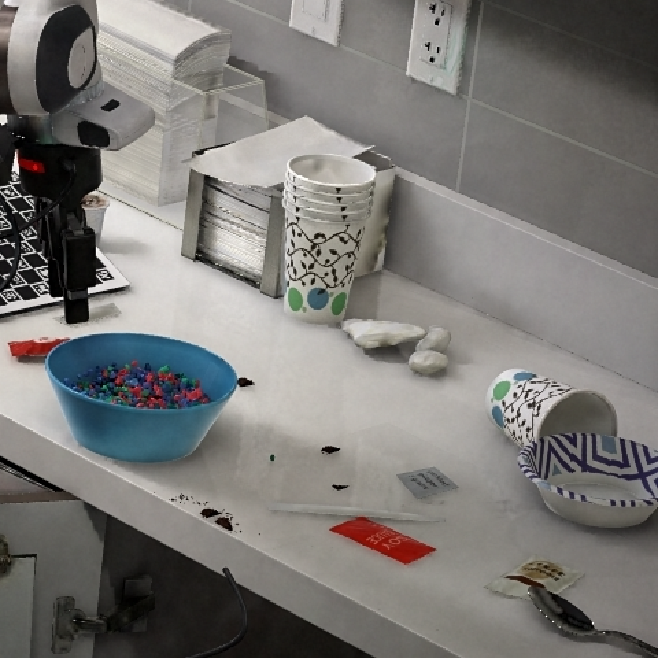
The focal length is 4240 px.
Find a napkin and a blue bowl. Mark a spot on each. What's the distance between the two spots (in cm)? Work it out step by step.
Napkin: pixel (269, 152), depth ~ 426.6 cm
Blue bowl: pixel (165, 428), depth ~ 377.9 cm
Gap across the image ~ 28.7 cm
Depth gap = 426.6 - 377.9 = 48.7 cm
Total distance = sqrt(gap across the image**2 + depth gap**2) = sqrt(28.7**2 + 48.7**2) = 56.5 cm
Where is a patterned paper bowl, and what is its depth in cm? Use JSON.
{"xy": [588, 491], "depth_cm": 384.8}
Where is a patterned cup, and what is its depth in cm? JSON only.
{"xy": [506, 405], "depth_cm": 390.6}
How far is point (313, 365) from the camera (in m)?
4.06
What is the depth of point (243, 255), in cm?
425.1
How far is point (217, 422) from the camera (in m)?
3.91
